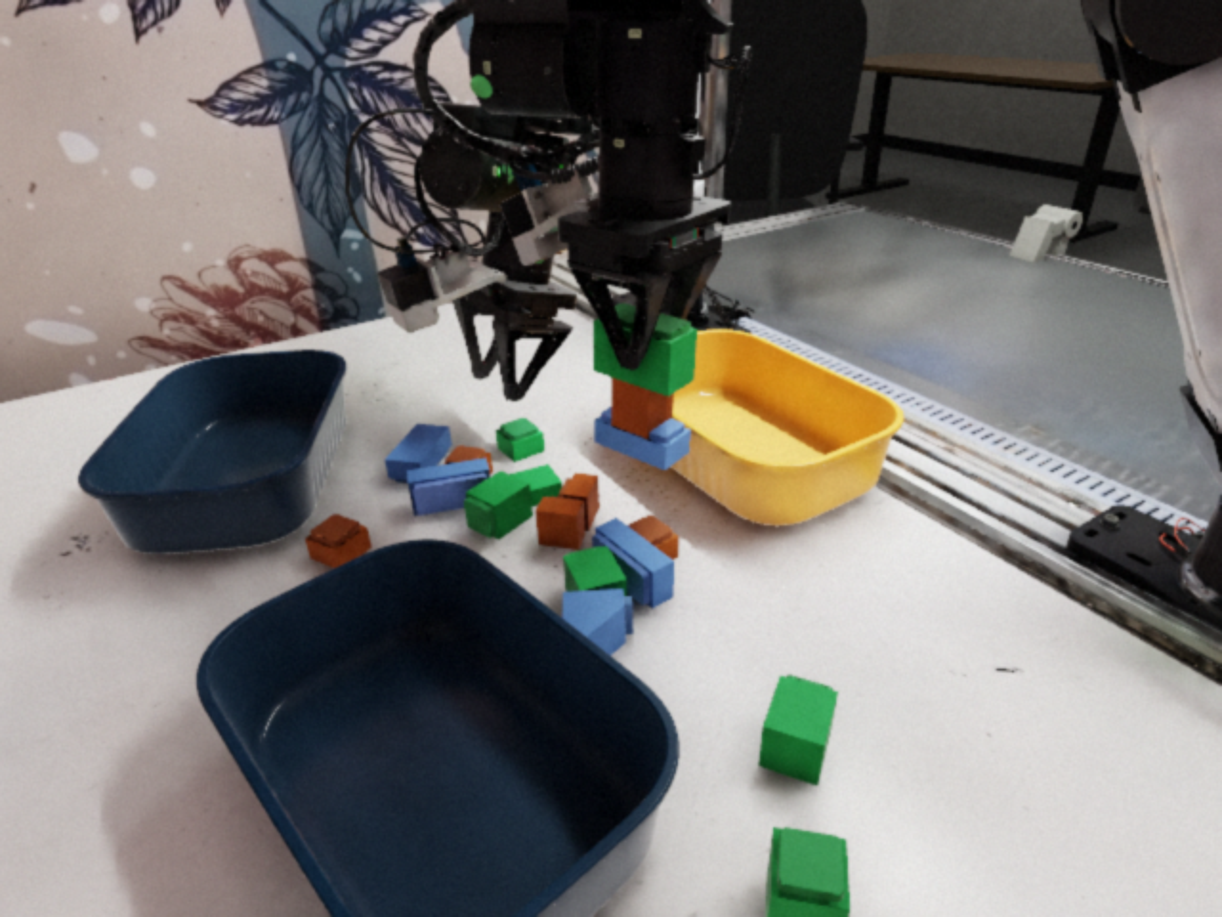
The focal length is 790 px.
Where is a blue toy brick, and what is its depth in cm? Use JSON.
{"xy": [653, 589], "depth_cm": 52.1}
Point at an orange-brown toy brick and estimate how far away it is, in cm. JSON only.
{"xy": [346, 537], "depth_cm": 57.3}
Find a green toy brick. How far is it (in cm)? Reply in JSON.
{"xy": [676, 342], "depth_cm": 50.7}
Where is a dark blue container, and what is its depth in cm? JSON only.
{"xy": [163, 495], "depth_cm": 54.6}
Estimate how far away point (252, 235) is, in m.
0.941
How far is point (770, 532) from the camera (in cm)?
59.9
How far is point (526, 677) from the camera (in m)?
0.466
